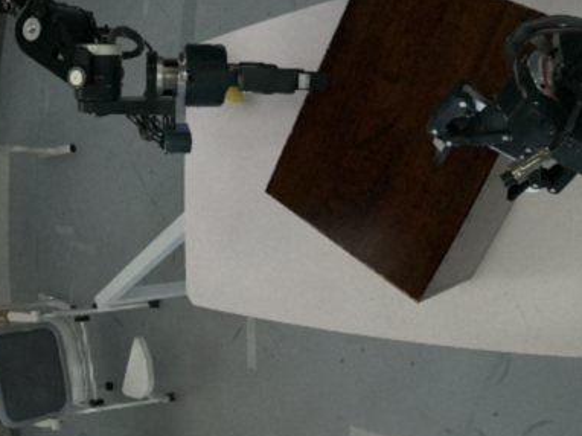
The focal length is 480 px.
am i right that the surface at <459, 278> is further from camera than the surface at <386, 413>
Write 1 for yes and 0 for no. 0
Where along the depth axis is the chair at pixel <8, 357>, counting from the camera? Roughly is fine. Approx. 1.76 m
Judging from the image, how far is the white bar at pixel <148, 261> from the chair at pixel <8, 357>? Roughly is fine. Approx. 0.89 m
